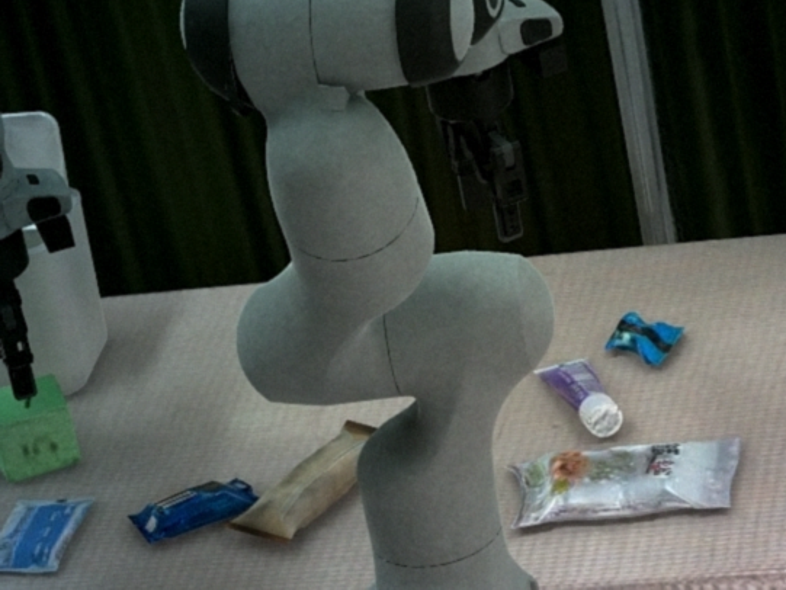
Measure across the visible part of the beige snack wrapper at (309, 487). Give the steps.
Actual size ≈ 5.1 cm
Edges: (293, 468), (327, 508)
Apparent size = √((327 - 293)² + (508 - 468)²) = 52 px
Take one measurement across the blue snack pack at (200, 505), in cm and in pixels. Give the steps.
Actual size ≈ 11.4 cm
Edges: (136, 528), (252, 487)
Apparent size = √((252 - 136)² + (528 - 487)²) = 123 px
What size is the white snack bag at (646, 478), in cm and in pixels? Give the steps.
Actual size ≈ 19.4 cm
Edges: (521, 491), (734, 470)
Apparent size = √((734 - 521)² + (491 - 470)²) = 214 px
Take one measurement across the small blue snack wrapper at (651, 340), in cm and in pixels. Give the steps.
Actual size ≈ 6.0 cm
Edges: (616, 328), (672, 348)
Apparent size = √((672 - 616)² + (348 - 328)²) = 59 px
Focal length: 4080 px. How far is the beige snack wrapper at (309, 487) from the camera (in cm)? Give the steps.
Distance = focal length × actual size / apparent size = 4080 × 5.1 / 52 = 400.2 cm
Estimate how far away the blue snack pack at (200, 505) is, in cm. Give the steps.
Distance = focal length × actual size / apparent size = 4080 × 11.4 / 123 = 378.1 cm
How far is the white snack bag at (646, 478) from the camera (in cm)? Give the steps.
Distance = focal length × actual size / apparent size = 4080 × 19.4 / 214 = 369.9 cm
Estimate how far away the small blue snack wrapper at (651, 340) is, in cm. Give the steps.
Distance = focal length × actual size / apparent size = 4080 × 6.0 / 59 = 414.9 cm
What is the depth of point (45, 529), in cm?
374.5
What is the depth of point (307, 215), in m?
3.048
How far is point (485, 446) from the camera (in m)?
3.303
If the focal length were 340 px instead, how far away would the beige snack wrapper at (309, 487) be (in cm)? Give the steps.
Distance = focal length × actual size / apparent size = 340 × 5.1 / 52 = 33.3 cm
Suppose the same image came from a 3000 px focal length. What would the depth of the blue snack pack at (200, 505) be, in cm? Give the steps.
Distance = focal length × actual size / apparent size = 3000 × 11.4 / 123 = 278.0 cm
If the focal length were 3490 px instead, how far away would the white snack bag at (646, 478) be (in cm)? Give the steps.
Distance = focal length × actual size / apparent size = 3490 × 19.4 / 214 = 316.4 cm
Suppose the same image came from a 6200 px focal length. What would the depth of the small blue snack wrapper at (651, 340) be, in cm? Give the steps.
Distance = focal length × actual size / apparent size = 6200 × 6.0 / 59 = 630.5 cm
